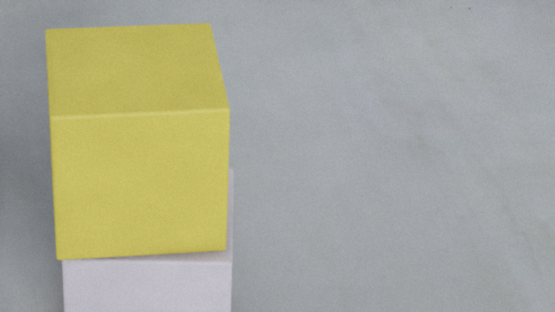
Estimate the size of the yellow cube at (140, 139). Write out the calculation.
Physical span ≈ 8.3 cm
Edge pixels: (135, 26), (146, 254)
Span in pixels = sqrt((146 - 135)^2 + (254 - 26)^2) = 228 px
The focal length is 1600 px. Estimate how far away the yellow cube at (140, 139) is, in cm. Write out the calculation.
Depth = focal length * physical span / span in pixels = 1600 * 8.3 / 228 = 58.2 cm
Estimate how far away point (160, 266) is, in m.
0.562
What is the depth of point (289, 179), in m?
0.712
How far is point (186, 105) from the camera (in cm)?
53.5
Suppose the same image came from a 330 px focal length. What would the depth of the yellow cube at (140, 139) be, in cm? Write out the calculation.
Depth = focal length * physical span / span in pixels = 330 * 8.3 / 228 = 12.0 cm
